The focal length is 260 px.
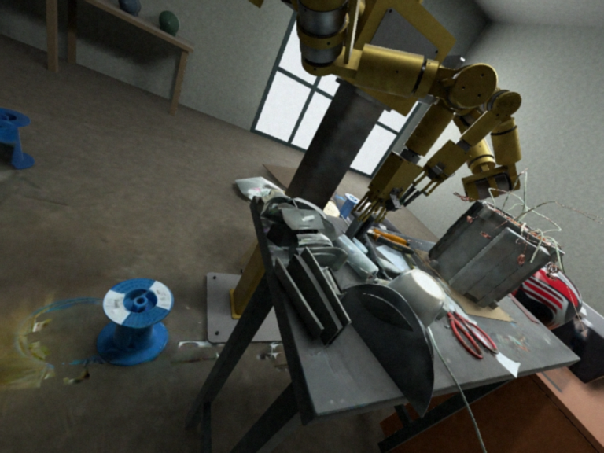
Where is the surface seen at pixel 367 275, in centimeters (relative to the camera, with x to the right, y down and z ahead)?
(13.8, 10.4, 53.9)

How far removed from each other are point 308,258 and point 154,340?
104.5cm

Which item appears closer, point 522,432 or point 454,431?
point 522,432

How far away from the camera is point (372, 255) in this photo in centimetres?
63.4

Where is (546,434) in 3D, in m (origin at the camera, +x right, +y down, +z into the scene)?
(0.762, 0.647, 0.795)

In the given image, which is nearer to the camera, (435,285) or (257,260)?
(435,285)

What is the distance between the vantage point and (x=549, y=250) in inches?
24.19

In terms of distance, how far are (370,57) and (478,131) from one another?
492 millimetres

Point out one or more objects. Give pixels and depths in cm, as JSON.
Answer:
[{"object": "large grey ribbed block", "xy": [484, 243], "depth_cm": 67.8}, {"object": "red handled scissors", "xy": [480, 356], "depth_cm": 51.5}, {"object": "dark grey curved plate", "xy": [384, 309], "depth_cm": 40.1}, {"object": "blue wire spool", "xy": [116, 343], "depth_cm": 101.9}, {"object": "long grey channel", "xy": [321, 309], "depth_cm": 38.1}]

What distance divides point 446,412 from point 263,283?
967mm

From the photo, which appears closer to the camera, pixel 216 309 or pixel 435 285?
pixel 435 285

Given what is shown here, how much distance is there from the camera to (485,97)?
0.41m

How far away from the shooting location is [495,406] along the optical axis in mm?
915

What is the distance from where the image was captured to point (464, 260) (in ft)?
2.33

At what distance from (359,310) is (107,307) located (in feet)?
3.02

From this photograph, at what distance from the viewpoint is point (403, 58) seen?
0.43 meters

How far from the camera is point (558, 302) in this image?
0.86 meters

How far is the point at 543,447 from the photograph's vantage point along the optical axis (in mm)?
796
